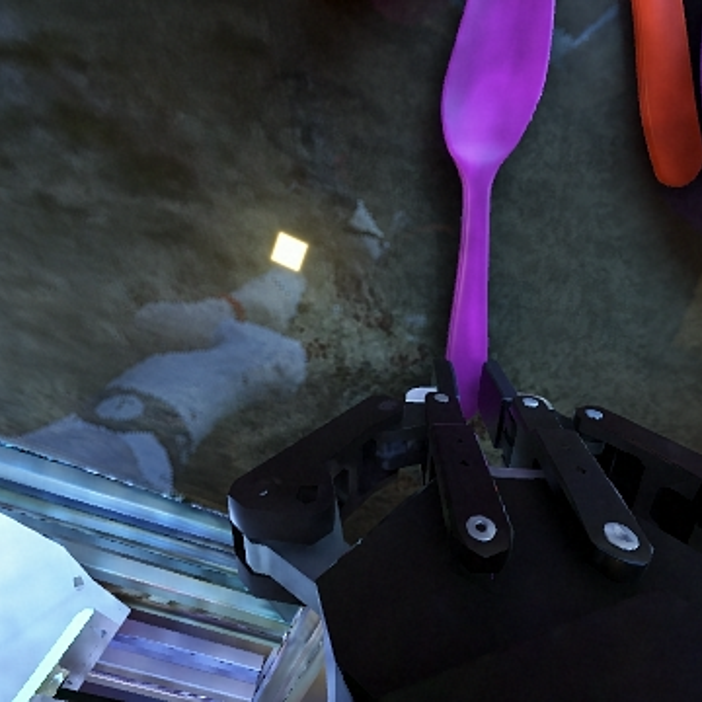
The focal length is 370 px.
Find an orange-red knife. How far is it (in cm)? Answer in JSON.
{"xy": [669, 127], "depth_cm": 12.9}
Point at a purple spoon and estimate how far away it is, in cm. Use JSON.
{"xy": [515, 59], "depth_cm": 12.1}
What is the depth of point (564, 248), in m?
0.153
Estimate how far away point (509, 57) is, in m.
0.121
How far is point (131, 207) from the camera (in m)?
0.152
